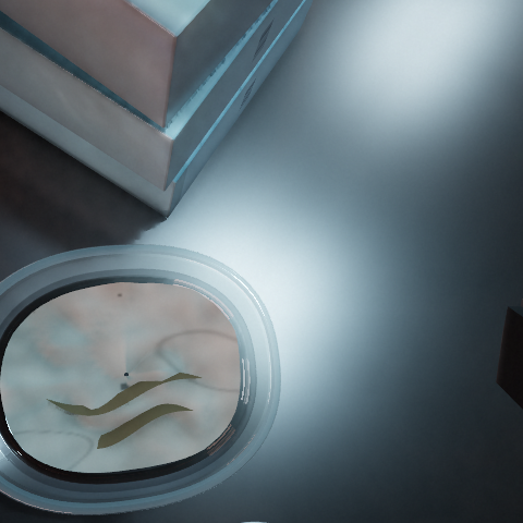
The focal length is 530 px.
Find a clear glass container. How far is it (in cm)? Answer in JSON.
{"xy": [143, 329], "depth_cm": 32.0}
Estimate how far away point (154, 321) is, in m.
0.32
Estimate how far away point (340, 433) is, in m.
0.34
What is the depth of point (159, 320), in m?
0.32
